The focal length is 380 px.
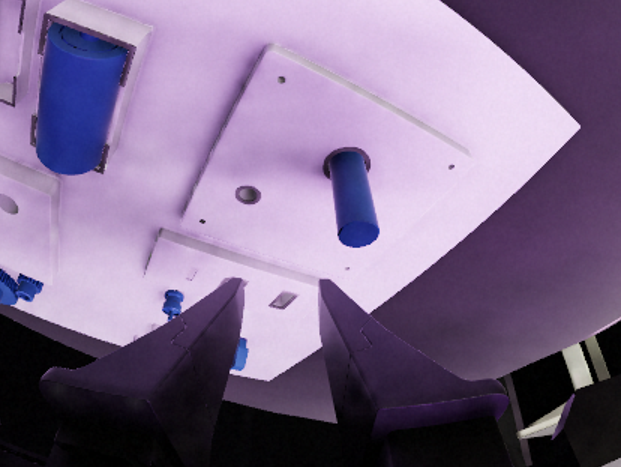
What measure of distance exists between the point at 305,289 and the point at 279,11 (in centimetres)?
17.0

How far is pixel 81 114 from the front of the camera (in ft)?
0.383

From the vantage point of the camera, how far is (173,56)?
0.436 feet

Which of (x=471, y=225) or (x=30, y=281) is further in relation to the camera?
(x=30, y=281)

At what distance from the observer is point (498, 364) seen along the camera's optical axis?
0.456 metres

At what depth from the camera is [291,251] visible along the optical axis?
0.706ft

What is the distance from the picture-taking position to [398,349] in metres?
0.084

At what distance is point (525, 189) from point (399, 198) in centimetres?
9.0

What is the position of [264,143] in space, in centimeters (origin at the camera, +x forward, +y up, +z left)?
(15.8, 3.8, 1.9)

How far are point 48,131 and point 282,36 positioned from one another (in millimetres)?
98

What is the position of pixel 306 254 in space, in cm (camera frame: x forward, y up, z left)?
(21.8, -1.2, 0.2)

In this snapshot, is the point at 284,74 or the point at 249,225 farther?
the point at 249,225

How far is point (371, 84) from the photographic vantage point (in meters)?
0.148

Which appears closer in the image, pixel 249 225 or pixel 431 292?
pixel 249 225

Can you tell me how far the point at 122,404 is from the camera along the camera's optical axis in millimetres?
64

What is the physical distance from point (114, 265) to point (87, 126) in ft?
0.459

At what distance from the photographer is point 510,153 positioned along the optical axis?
7.00 inches
